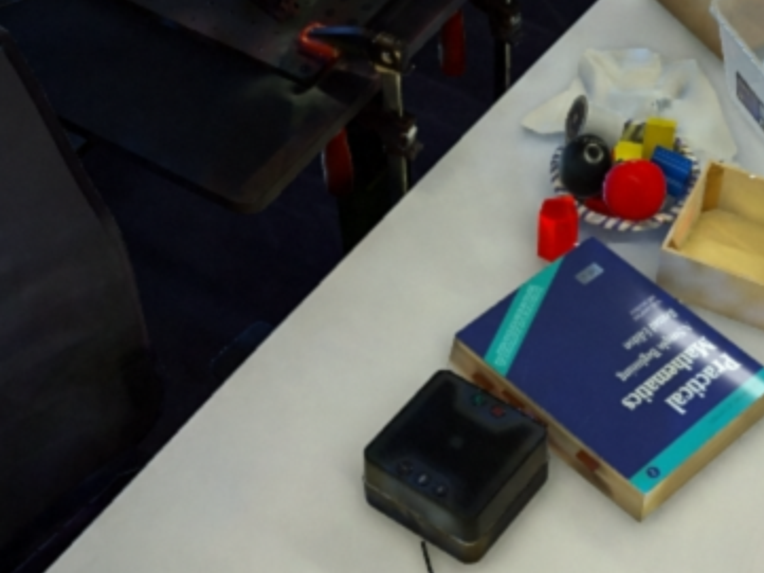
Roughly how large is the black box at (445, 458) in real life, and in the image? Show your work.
Actual size ≈ 13.8 cm
Edges: (388, 423), (524, 507)
Size in pixels = √((524 − 388)² + (507 − 423)²) = 160 px
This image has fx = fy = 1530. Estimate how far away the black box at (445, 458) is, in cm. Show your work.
Distance = focal length × actual size / size in pixels = 1530 × 13.8 / 160 = 132.0 cm
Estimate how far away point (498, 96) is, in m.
1.663
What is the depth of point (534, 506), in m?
1.339
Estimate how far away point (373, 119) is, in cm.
146.7
